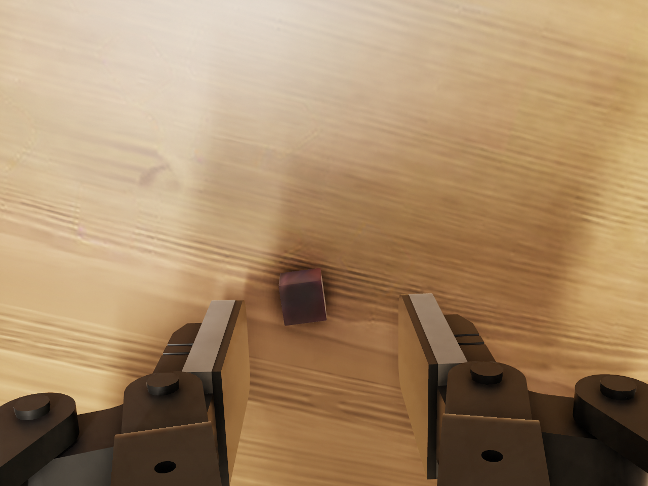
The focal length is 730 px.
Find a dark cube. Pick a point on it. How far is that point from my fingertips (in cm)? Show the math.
Where the fingertips would meet: at (323, 350), depth ≈ 15.4 cm
Dark cube: at (312, 308), depth ≈ 18.4 cm
Ahead = object depth - fingertip depth = 18.4 - 15.4 = 3.0 cm
Right of the fingertips ≈ -0.3 cm
Down from the fingertips ≈ -0.6 cm
Straight-line distance = sqrt(ahead^2 + right^2 + down^2) = sqrt(3.0^2 + (-0.3)^2 + (-0.6)^2) = 3.1 cm
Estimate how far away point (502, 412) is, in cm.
10.4
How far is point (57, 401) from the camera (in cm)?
11.1
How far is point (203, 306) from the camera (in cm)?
19.4
